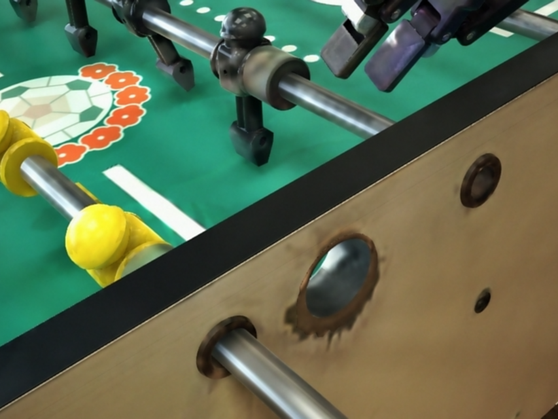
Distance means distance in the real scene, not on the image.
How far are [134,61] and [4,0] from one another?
0.23 meters

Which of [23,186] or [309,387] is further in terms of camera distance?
[23,186]

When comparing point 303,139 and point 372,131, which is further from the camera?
point 303,139

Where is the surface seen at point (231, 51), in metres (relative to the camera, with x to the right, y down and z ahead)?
(-0.029, -0.095, 0.474)

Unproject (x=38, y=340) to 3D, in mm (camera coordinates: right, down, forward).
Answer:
(-81, 44, 268)

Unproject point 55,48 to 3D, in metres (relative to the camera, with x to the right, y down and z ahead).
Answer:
(-0.203, -0.146, 0.719)

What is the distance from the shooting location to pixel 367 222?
33.0 centimetres

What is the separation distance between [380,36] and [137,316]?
0.21m

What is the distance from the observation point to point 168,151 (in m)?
0.56

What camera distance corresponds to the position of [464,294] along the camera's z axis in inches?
16.23

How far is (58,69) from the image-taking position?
68.4 centimetres

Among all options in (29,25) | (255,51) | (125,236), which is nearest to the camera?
(125,236)

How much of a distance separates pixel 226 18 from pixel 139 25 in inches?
4.46

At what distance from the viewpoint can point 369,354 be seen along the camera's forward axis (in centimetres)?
37.7

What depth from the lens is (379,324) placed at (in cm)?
37.1

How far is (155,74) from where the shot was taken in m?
0.66

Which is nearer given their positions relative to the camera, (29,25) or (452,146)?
(452,146)

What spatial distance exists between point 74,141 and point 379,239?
31.9 cm

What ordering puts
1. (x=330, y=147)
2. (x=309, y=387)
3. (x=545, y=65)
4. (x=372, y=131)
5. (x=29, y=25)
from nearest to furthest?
(x=309, y=387) < (x=545, y=65) < (x=372, y=131) < (x=330, y=147) < (x=29, y=25)

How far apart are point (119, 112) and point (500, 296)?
12.83 inches

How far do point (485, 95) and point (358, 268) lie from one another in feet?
0.33

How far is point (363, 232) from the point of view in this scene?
0.33 m

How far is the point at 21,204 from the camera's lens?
527 mm
